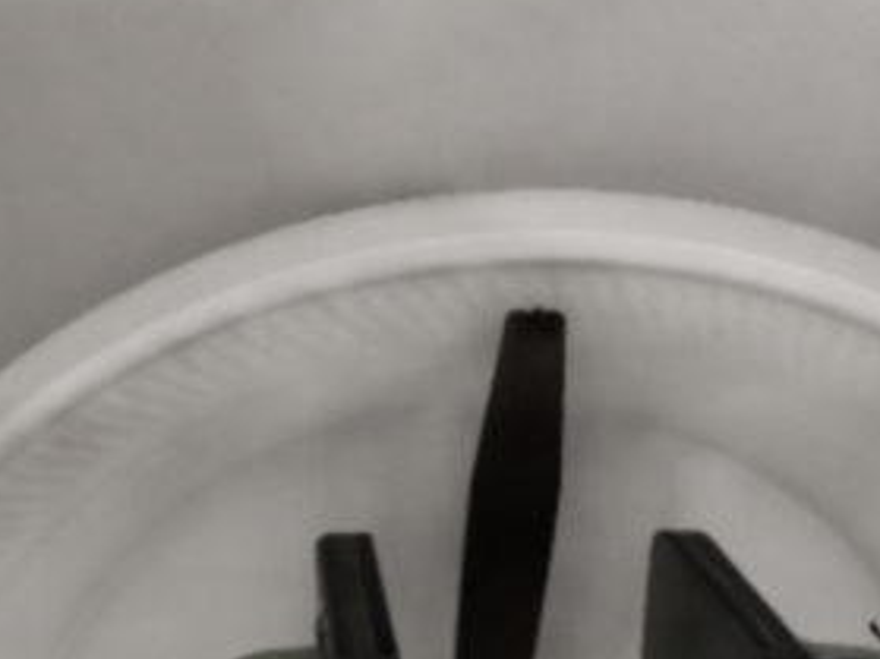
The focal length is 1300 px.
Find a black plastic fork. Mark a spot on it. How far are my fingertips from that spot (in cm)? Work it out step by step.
Where the fingertips would meet: pixel (505, 597), depth ≈ 16.9 cm
Black plastic fork: pixel (512, 424), depth ≈ 17.0 cm
Forward = object depth - fingertip depth = 17.0 - 16.9 = 0.1 cm
Right of the fingertips ≈ 0.1 cm
Down from the fingertips ≈ -2.3 cm
Total distance = sqrt(forward^2 + right^2 + down^2) = sqrt(0.1^2 + 0.1^2 + (-2.3)^2) = 2.3 cm
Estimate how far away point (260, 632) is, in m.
0.207
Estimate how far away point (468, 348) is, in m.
0.175
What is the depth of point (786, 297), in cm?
16.0
